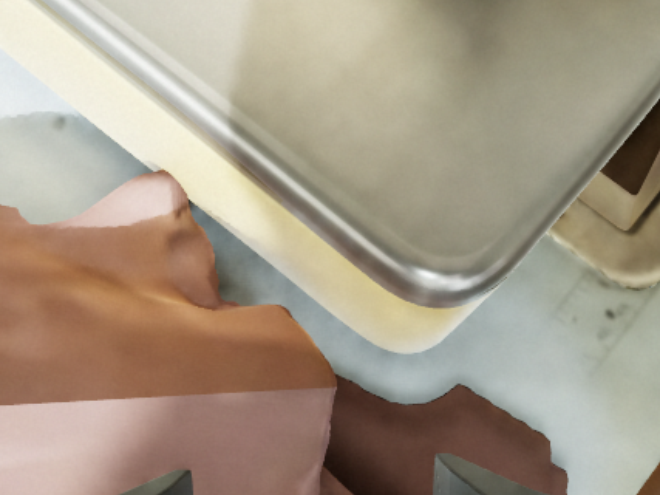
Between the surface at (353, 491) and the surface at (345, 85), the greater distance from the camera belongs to the surface at (353, 491).
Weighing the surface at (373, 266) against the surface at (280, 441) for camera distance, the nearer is the surface at (373, 266).
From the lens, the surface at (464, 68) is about 15 centimeters away.
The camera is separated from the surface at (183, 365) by 17 centimeters.
